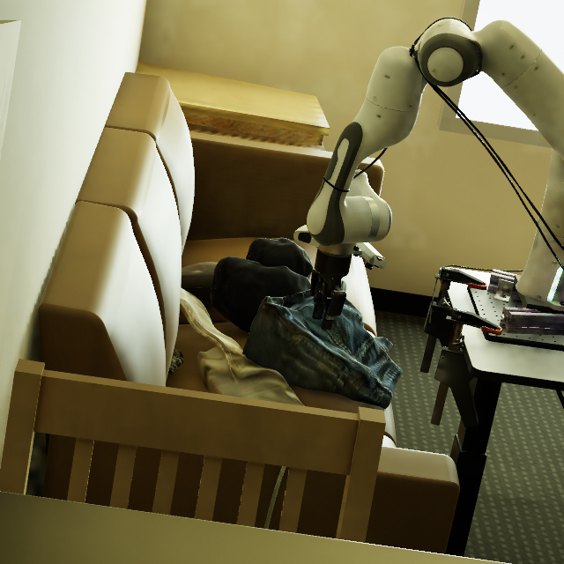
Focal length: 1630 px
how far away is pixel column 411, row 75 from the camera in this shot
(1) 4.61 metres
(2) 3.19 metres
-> 2
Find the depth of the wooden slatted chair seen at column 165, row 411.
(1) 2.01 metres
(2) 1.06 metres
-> 1
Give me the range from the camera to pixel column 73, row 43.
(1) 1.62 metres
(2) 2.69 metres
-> 2
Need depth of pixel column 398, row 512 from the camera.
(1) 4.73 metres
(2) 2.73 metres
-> 2
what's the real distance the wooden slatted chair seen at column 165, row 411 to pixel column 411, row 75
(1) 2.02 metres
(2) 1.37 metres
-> 2
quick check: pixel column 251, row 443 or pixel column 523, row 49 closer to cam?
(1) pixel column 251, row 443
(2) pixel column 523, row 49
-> 1
